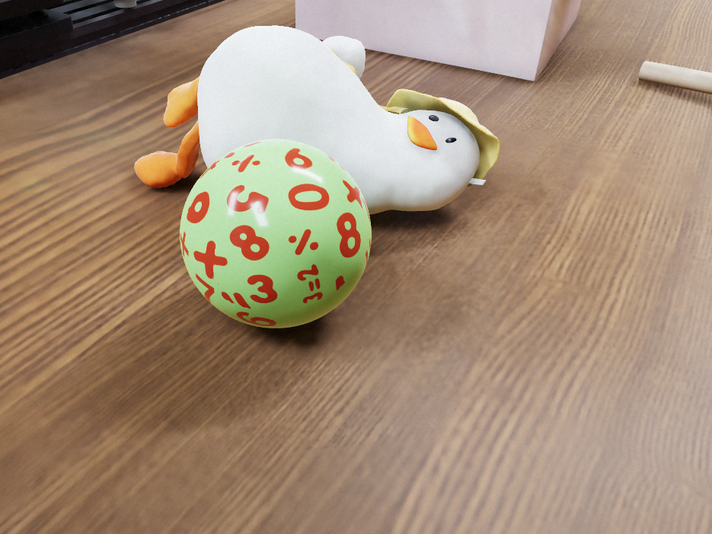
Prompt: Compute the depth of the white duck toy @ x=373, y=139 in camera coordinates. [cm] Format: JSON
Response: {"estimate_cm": 27.3}

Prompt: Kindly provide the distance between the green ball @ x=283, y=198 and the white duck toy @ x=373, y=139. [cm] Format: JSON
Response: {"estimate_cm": 8.6}

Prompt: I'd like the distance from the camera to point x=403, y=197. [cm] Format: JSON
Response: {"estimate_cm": 28.0}

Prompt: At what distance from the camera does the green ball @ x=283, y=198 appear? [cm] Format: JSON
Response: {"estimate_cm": 19.9}

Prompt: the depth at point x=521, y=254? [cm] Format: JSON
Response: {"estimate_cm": 28.6}

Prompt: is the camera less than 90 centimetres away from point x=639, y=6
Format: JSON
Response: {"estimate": true}

